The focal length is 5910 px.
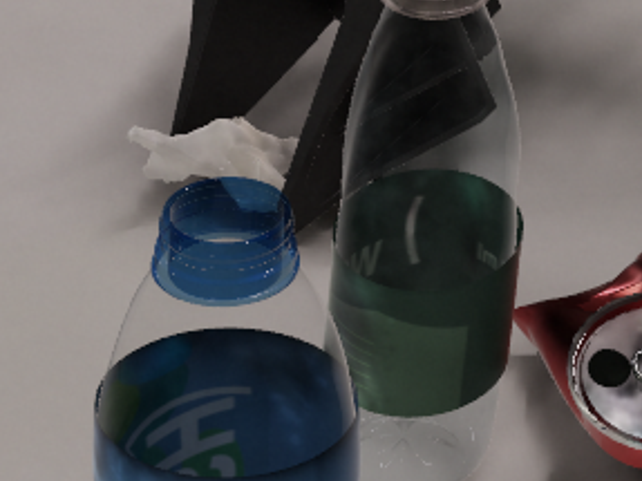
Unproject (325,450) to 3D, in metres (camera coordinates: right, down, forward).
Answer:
(0.001, 0.056, 1.572)

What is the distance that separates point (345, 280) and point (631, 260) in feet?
0.55

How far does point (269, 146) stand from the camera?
1.95 m

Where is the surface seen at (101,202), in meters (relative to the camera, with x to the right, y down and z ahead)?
(-0.072, -0.013, 1.953)

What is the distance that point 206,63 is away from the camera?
1.95m

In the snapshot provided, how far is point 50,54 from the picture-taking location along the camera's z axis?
79.99 inches

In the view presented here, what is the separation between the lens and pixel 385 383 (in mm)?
1787

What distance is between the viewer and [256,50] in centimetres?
196.7

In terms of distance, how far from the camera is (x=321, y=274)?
1.92 meters

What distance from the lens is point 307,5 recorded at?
77.94 inches

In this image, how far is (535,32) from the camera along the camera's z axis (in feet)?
6.70

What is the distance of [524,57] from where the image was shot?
6.653 ft

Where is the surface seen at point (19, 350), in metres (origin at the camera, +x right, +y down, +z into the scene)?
(-0.096, 0.035, 1.881)
